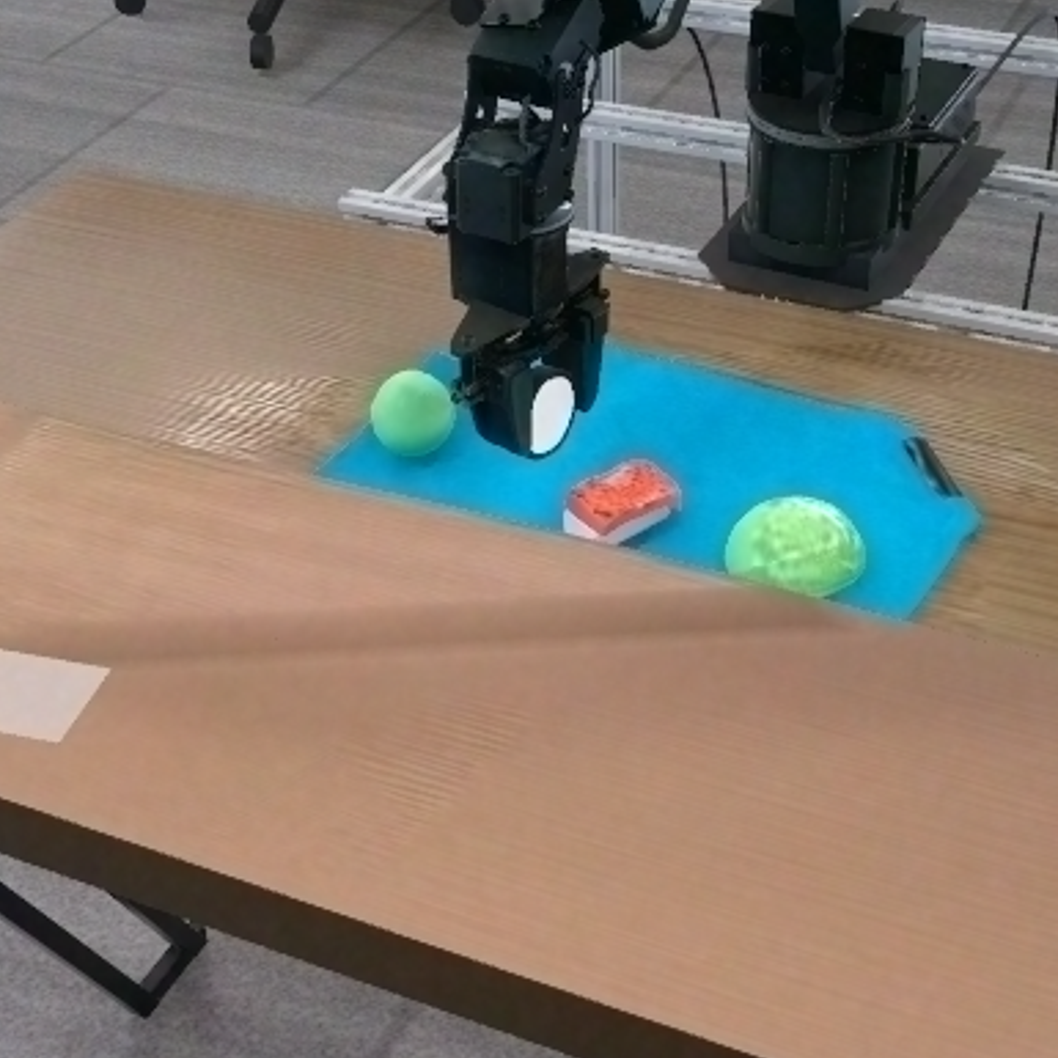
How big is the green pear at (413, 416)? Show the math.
Actual span ≈ 4.2 cm
Edge pixels: (413, 370), (413, 456)
Span in the image = 456 - 370 = 86 px
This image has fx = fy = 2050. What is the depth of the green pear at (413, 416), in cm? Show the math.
Distance = focal length * actual span / span in the image = 2050 * 4.2 / 86 = 100.1 cm
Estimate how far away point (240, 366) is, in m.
1.120
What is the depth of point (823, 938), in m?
0.590
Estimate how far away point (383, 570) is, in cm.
74.4
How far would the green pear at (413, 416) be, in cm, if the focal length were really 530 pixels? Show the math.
Distance = focal length * actual span / span in the image = 530 * 4.2 / 86 = 25.9 cm
